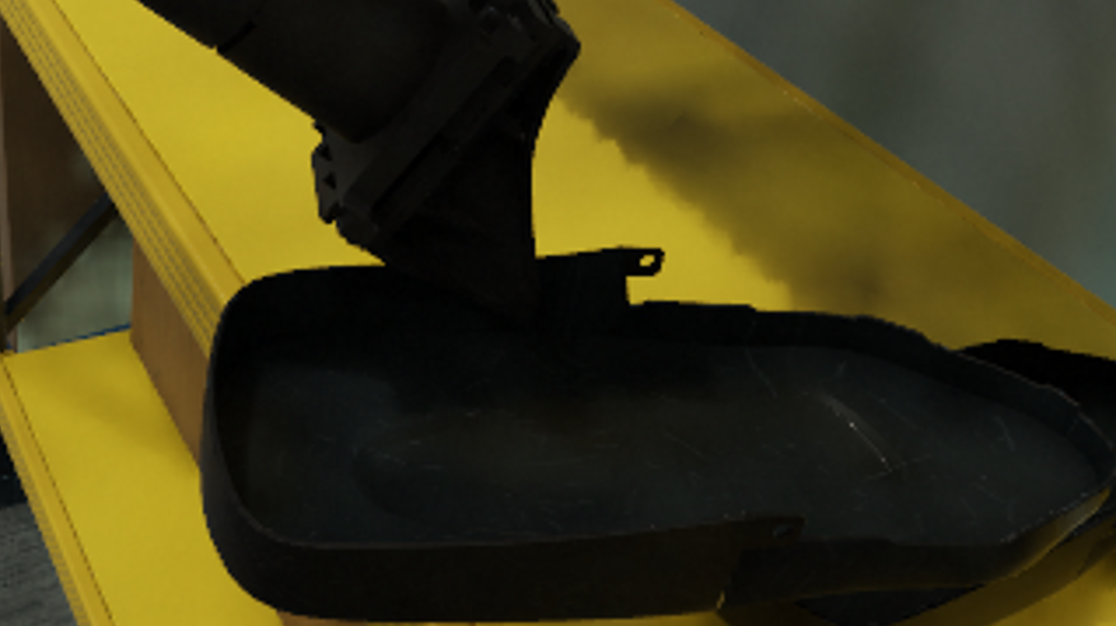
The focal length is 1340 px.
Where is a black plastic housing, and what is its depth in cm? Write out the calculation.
Location: (592, 456)
Edge pixels: (200, 452), (1080, 410)
Size in the image = √((1080 - 200)² + (452 - 410)²) = 881 px
Real size ≈ 32.6 cm
Depth = focal length × real size / size in the image = 1340 × 32.6 / 881 = 49.6 cm
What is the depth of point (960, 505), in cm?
46.4
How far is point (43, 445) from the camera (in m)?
1.332
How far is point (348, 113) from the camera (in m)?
0.426
